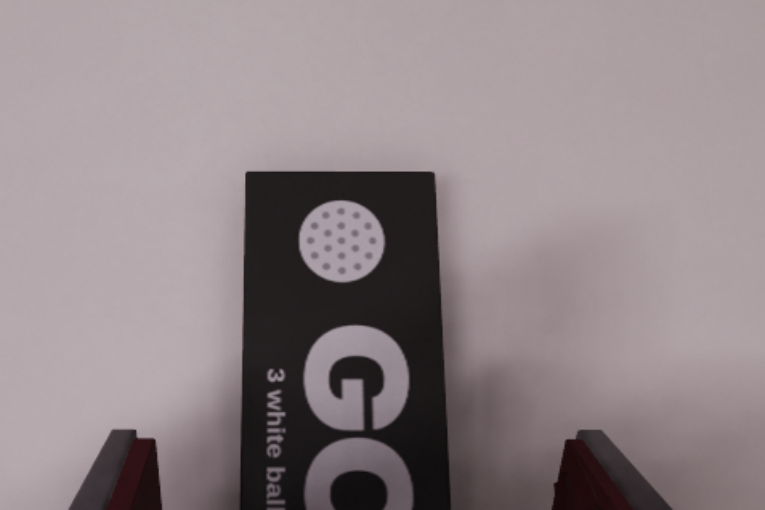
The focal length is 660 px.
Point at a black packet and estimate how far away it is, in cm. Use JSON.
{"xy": [337, 281], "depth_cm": 13.6}
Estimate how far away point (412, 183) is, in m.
0.141
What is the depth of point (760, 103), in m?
0.186
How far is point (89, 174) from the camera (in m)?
0.178
